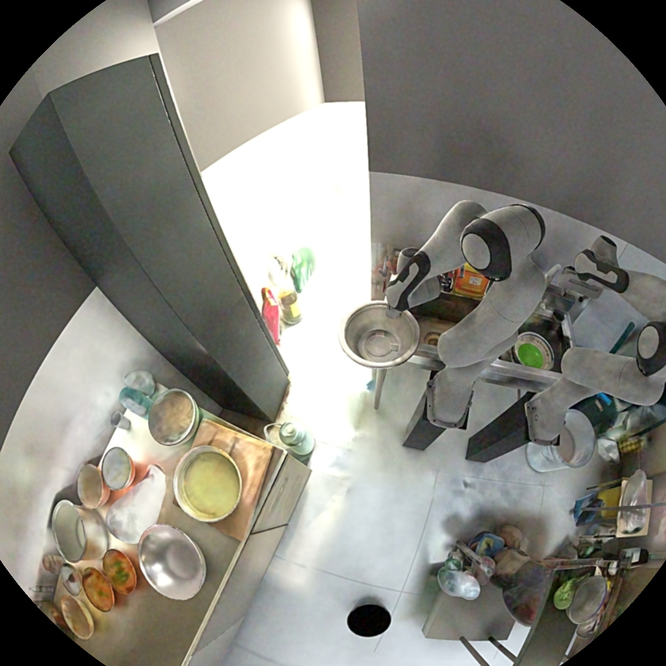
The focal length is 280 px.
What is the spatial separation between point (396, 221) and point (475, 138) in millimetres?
525

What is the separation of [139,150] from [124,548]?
1.43 metres

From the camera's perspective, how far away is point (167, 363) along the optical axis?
1277 millimetres

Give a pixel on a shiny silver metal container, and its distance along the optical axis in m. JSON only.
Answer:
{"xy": [161, 562], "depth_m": 0.645}

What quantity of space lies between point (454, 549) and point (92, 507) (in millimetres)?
1802

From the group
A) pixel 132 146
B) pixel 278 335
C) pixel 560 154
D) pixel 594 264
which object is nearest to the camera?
pixel 132 146

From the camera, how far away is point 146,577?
0.55 meters

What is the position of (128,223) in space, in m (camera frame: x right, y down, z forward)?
(-0.528, -0.281, 0.542)

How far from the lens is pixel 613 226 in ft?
2.21

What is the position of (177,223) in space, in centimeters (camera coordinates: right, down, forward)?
(-48.0, -33.6, 71.7)

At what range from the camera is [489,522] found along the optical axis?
1.21m

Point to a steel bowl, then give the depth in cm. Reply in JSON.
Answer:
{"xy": [378, 348], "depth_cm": 109.0}

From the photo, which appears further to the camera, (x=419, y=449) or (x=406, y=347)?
(x=419, y=449)

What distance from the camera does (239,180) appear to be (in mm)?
1645

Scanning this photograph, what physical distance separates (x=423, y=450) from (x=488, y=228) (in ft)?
4.90

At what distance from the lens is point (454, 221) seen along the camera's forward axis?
0.51m

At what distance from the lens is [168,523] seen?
0.75 metres

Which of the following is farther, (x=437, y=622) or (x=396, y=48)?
(x=437, y=622)

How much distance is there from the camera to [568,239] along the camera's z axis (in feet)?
2.78
